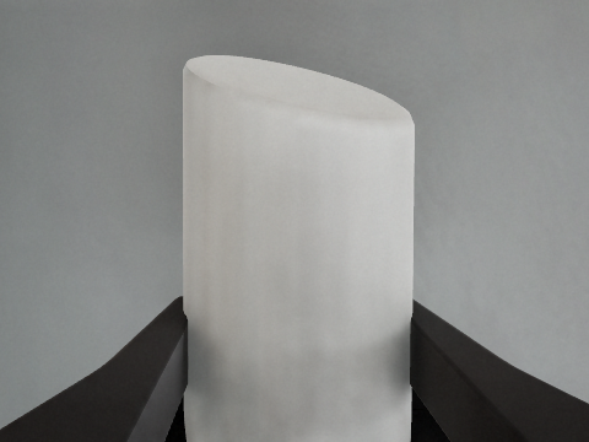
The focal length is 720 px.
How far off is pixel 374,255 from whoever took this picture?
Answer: 9.5 centimetres
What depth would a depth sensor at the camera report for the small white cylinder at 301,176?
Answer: 9.1 centimetres
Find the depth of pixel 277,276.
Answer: 9.2 centimetres
